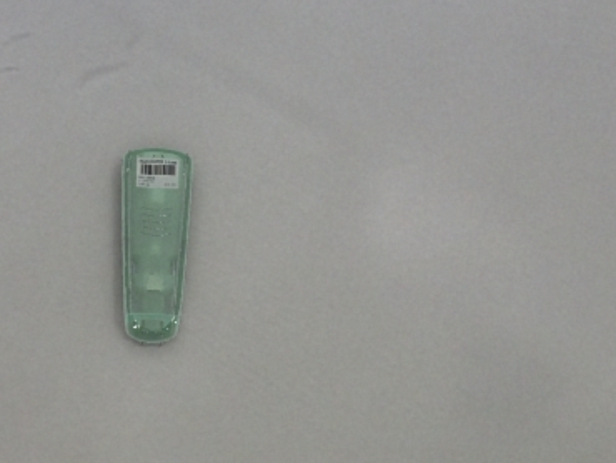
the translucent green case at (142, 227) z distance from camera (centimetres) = 88.8
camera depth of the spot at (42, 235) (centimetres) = 89.8
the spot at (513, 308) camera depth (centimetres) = 90.0
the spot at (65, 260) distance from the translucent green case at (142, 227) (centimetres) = 3.3
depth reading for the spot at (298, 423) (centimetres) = 86.1
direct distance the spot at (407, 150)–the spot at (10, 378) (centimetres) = 19.5
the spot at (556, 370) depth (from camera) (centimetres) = 88.6
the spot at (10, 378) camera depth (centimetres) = 86.0
